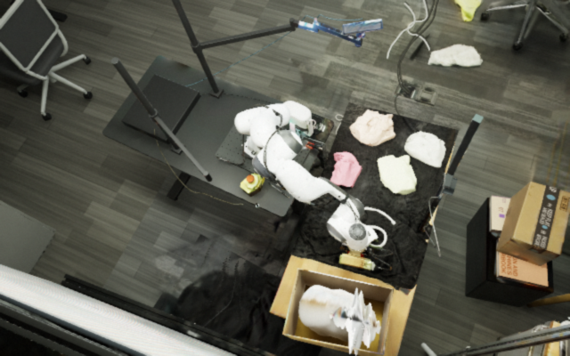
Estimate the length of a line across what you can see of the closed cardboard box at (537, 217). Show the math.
Physical size ~ 40.7 cm
Endpoints: (526, 261), (547, 185)
Size in the image = sqrt((547 - 526)**2 + (261 - 185)**2) = 79 px
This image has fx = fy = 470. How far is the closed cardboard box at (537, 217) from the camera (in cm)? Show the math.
Distance = focal length * physical size / size in the image = 470 * 40.7 / 79 = 242.1 cm
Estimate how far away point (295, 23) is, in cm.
223.8
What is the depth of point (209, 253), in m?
3.225
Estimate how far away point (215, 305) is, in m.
3.093
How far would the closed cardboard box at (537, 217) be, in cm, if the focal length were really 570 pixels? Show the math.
Distance = focal length * physical size / size in the image = 570 * 40.7 / 79 = 293.7 cm
